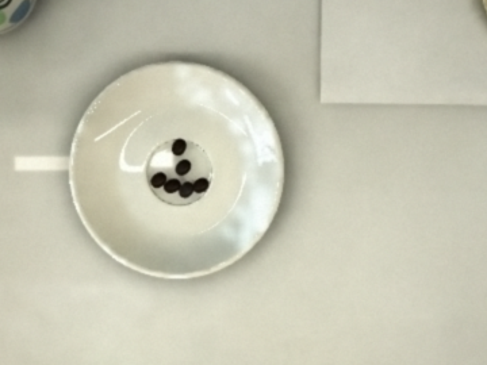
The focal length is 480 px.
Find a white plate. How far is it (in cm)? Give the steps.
Pixel: (119, 199)
Edge pixels: (176, 60), (176, 278)
Apparent size = 278 − 60 = 218 px
True size ≈ 12.0 cm
Distance = focal length × true size / apparent size = 480 × 12.0 / 218 = 26.4 cm
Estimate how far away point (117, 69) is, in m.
0.28
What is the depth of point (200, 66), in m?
0.26
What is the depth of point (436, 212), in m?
0.28
